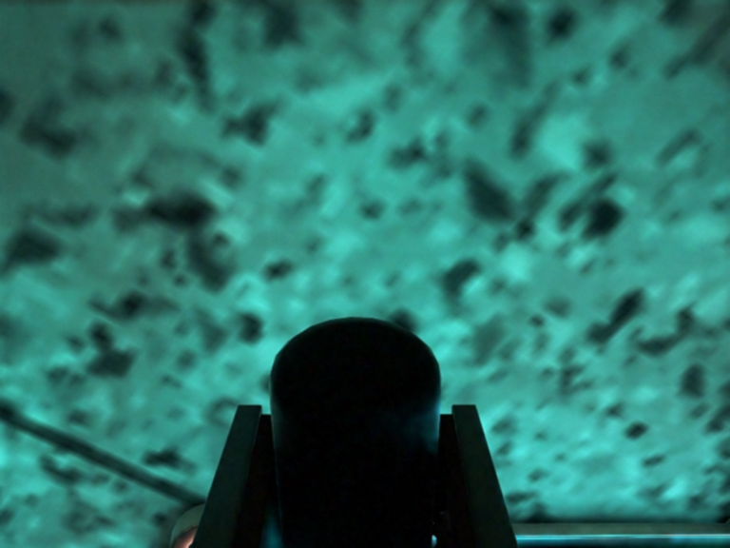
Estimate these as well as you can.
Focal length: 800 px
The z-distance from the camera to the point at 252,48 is 149 mm.
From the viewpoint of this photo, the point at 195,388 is 190 mm away.
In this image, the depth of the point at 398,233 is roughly 170 mm.
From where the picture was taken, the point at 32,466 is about 201 mm away.
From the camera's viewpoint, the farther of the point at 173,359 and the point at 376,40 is the point at 173,359.
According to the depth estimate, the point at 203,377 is 188 mm from the camera.
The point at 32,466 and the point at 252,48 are 122 mm apart.
